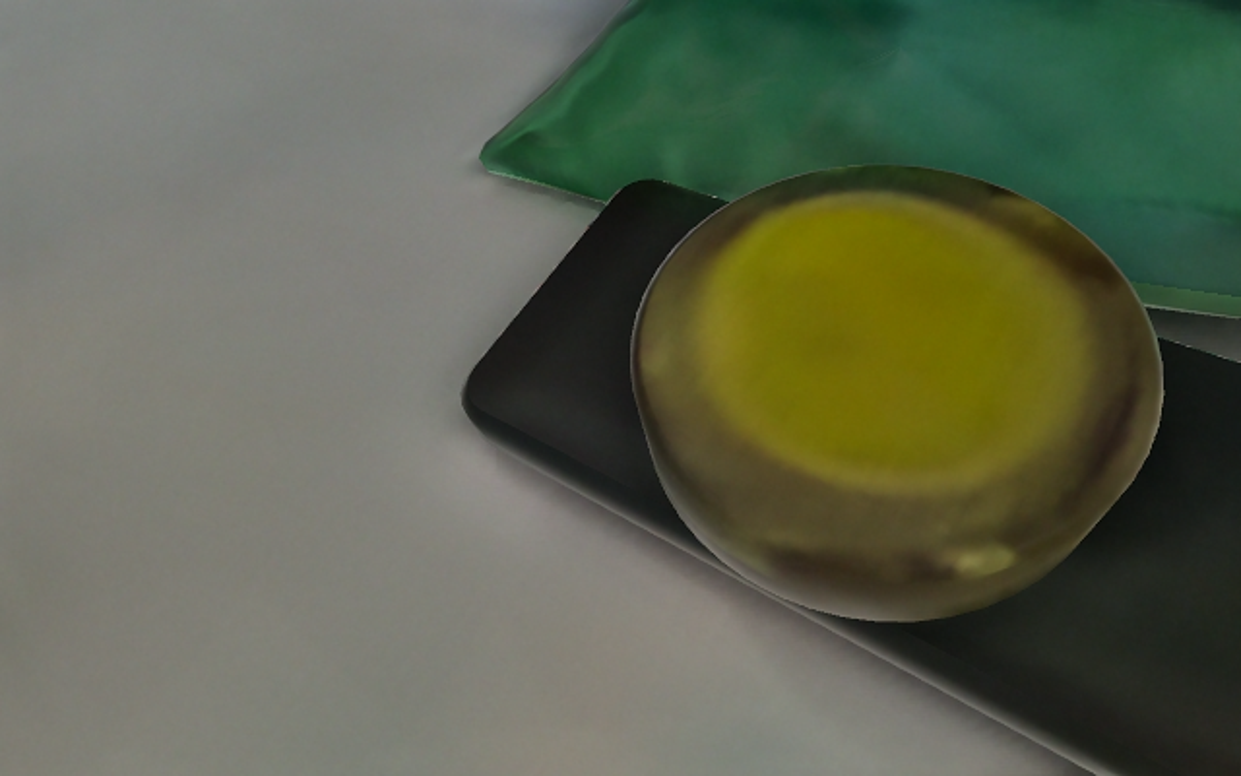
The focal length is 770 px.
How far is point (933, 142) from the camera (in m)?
0.146
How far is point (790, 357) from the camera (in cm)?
10.8
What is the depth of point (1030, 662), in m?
0.100
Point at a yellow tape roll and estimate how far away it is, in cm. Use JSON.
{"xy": [931, 435], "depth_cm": 9.8}
